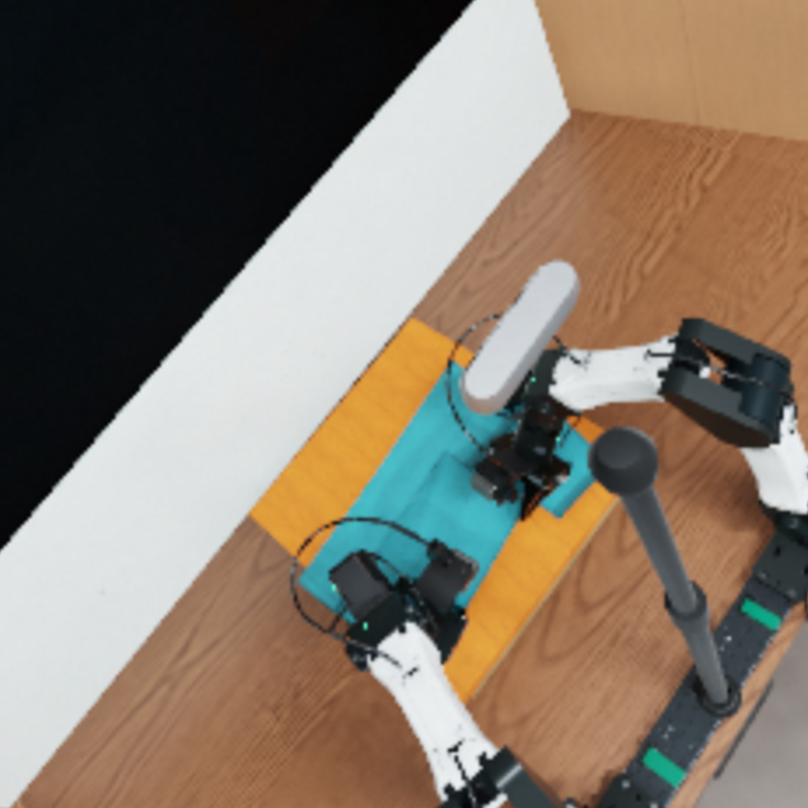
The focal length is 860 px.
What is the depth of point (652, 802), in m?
1.047
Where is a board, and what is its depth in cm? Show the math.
Position in the image: (362, 417)
Opposite edges: (276, 541), (440, 336)
Size in pixels = √((440 − 276)² + (541 − 336)²) = 263 px
Real size ≈ 43.3 cm
Depth = focal length × real size / size in pixels = 860 × 43.3 / 263 = 141.6 cm
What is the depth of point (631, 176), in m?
1.601
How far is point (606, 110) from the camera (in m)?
1.698
